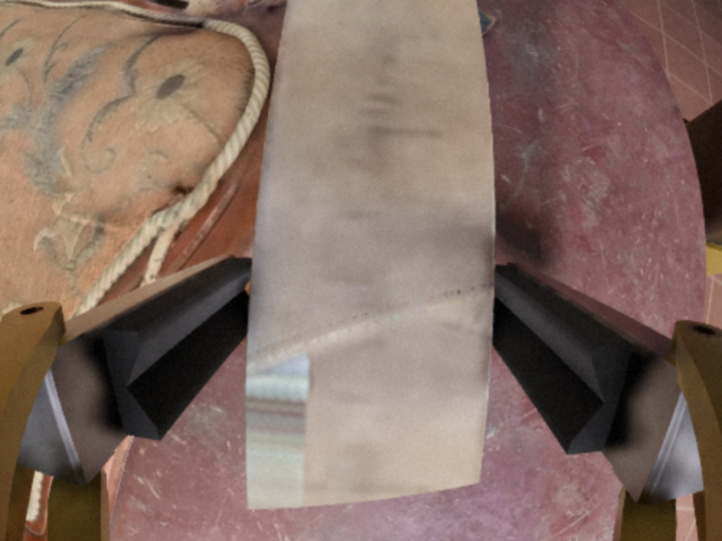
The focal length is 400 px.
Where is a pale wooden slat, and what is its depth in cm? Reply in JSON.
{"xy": [348, 296], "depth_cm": 10.8}
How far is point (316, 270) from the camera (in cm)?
10.9
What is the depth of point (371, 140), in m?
0.11
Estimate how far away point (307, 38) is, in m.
0.11
